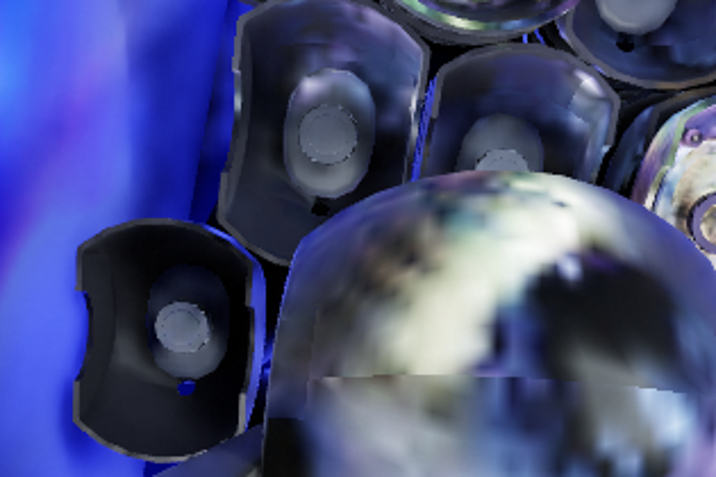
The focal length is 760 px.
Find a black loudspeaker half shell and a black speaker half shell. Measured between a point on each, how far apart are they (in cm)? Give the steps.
Black loudspeaker half shell: pixel (310, 53), depth ≈ 25.5 cm
Black speaker half shell: pixel (469, 434), depth ≈ 7.7 cm
Difference in the image plane ≈ 9.5 cm
Depth difference = 25.5 - 7.7 = 17.8 cm
Straight-line distance = √(difference in the image plane² + depth difference²) = √(9.5² + 17.8²) = 20.2 cm
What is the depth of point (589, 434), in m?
0.077
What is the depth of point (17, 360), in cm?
22.9
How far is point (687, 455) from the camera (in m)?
0.081
